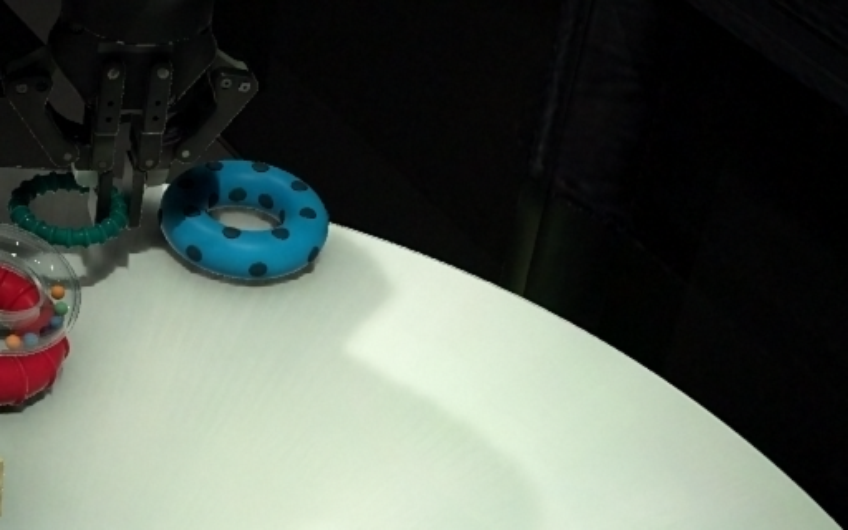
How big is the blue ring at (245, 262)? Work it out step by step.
Physical size ≈ 9.5 cm
Opposite edges: (159, 209), (327, 230)
Size in pixels = √((327 - 159)² + (230 - 209)²) = 169 px
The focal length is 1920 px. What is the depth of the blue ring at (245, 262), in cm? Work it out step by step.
Distance from the camera = focal length × physical size / size in pixels = 1920 × 9.5 / 169 = 107.9 cm
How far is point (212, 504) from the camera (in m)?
0.923
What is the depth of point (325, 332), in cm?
104.8
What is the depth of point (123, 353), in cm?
100.3
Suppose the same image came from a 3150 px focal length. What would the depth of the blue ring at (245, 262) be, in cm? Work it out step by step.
Distance from the camera = focal length × physical size / size in pixels = 3150 × 9.5 / 169 = 177.1 cm
